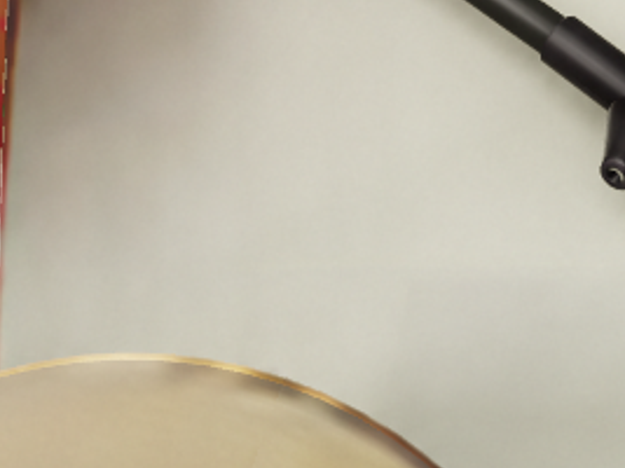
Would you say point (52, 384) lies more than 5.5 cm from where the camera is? yes
